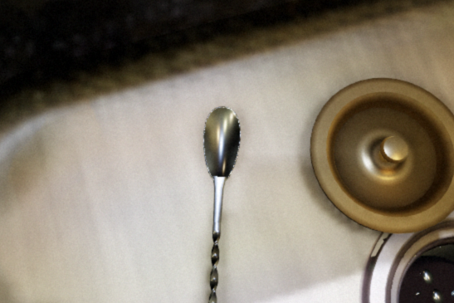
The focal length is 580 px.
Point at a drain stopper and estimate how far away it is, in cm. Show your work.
Location: (402, 154)
Edges: (386, 78), (386, 233)
Size in the image = 233 - 78 = 155 px
Actual size ≈ 8.1 cm
Distance = focal length · actual size / size in the image = 580 · 8.1 / 155 = 30.3 cm
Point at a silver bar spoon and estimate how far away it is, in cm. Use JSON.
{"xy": [215, 153], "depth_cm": 30.6}
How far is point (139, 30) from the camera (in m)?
0.293
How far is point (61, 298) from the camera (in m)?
0.281
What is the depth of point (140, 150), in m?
0.307
